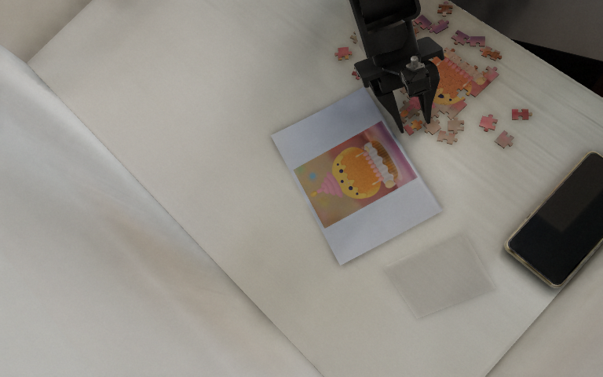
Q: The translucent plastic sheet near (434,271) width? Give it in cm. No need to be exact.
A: 10 cm
